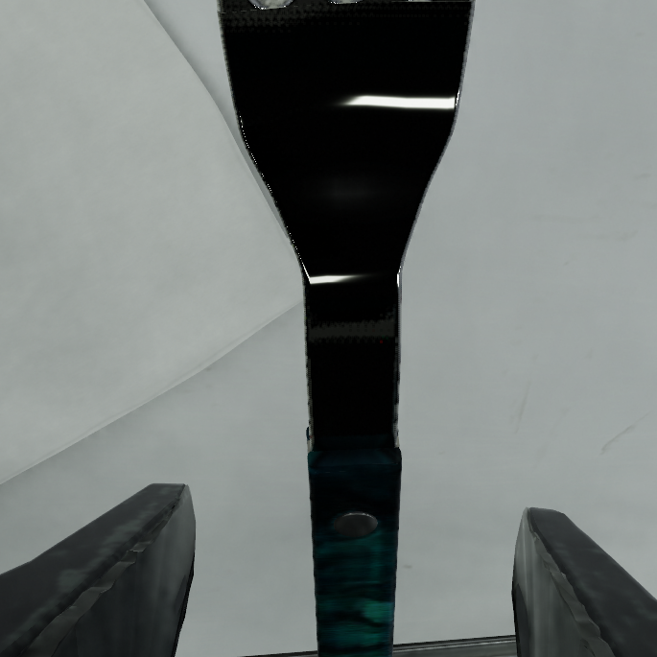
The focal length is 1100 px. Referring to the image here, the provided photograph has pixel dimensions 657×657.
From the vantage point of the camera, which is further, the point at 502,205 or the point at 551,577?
the point at 502,205

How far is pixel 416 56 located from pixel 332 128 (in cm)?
1.1

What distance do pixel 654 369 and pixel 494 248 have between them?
89mm

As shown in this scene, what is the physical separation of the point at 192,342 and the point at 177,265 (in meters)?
0.025

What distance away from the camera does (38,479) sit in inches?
12.52

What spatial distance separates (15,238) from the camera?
0.269 metres

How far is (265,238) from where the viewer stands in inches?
11.41

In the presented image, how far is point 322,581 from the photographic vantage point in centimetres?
15.7

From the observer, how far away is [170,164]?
0.269 meters

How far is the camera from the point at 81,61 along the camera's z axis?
24.7 cm

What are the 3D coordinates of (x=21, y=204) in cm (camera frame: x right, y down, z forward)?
(-7.3, -3.0, 26.4)

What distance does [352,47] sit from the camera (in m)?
0.109

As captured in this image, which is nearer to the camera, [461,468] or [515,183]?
[515,183]

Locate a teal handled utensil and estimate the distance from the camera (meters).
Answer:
[363,139], 0.115 meters

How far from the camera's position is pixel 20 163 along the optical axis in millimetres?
257

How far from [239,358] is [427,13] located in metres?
0.215

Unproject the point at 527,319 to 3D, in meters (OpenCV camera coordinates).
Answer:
(0.061, -0.003, 0.340)
